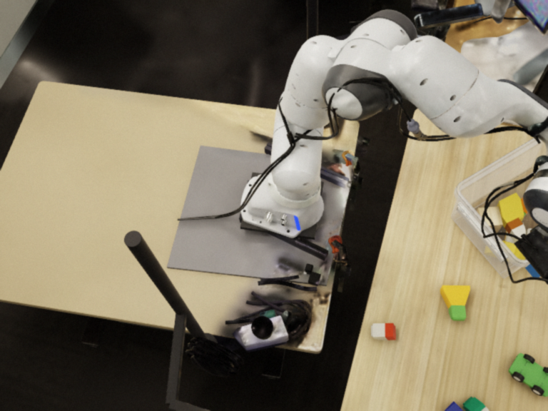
How far away from the viewer does the green toy car at x=523, y=372 sit? Answer in cm. A rough figure will do. Tell me briefly.
It's 134 cm away.
What distance separates the small white box at x=258, y=337 from the camera? Answer in cm. A rough figure will do. Tell me briefly.
141 cm.
The yellow block at x=514, y=218 is less than 200 cm from camera, true?
yes
Determine whether the surface at x=509, y=87 is located at a distance greater than 51 cm from the camera.
yes
So how far away from us is the surface at x=283, y=135 in this picture? Answer in cm. A rough figure will do. Tell me briefly.
Somewhere near 128 cm.
Let me know the depth of the surface at x=480, y=115. Answer in cm. A rough figure will do. Tell me briefly.
Roughly 95 cm from the viewpoint.
How far is the surface at x=93, y=330 from me, looking through this camera? Answer in cm. A rough figure will do. Tell me briefly.
The depth is 229 cm.
What's the camera's distance to the surface at x=49, y=314? Answer in cm. A rough figure will do. Tell me briefly.
241 cm from the camera.
